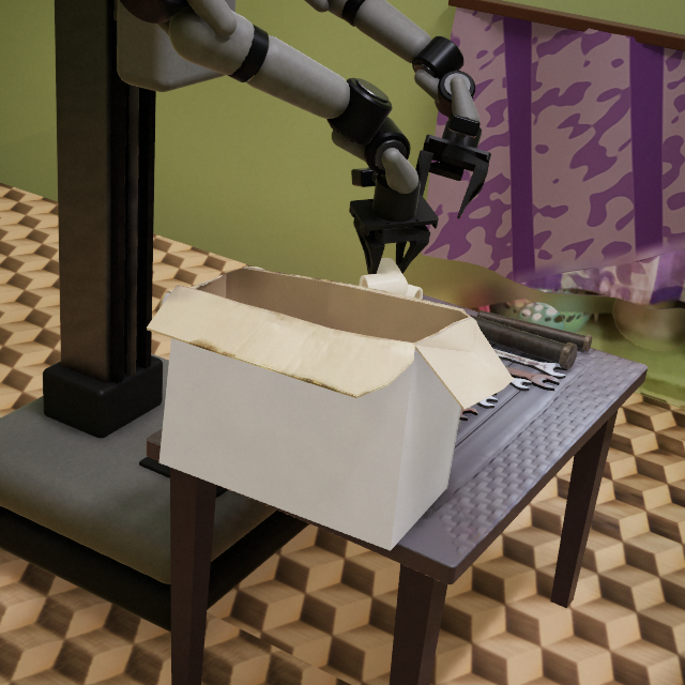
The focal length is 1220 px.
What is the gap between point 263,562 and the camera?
1.922 metres

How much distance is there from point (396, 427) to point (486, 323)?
55.7 centimetres

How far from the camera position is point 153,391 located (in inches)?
79.69

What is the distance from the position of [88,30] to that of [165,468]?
2.140ft

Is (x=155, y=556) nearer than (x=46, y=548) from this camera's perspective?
Yes

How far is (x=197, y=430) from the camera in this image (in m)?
1.424

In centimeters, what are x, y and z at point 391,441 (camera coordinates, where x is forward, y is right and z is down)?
(131.3, 5.2, 10.6)

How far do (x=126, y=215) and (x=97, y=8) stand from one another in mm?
315

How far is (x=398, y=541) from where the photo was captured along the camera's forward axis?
135.2cm

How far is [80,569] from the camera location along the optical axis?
1.809 m

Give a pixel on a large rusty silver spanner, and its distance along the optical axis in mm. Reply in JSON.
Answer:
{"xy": [538, 365], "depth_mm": 1771}

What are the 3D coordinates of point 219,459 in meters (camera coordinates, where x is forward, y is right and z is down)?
(1.417, -0.142, 0.136)

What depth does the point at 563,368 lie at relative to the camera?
1774 mm

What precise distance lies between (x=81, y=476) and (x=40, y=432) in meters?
0.148

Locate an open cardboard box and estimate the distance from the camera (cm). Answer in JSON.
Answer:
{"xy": [320, 435], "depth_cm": 134.7}

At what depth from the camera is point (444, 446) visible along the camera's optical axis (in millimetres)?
1407

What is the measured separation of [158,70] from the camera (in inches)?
64.09

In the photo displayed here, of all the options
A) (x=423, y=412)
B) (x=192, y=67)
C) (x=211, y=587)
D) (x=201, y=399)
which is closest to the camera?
(x=423, y=412)

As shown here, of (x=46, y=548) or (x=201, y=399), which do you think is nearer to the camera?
(x=201, y=399)

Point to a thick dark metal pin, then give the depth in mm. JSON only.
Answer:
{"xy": [504, 339], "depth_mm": 1810}
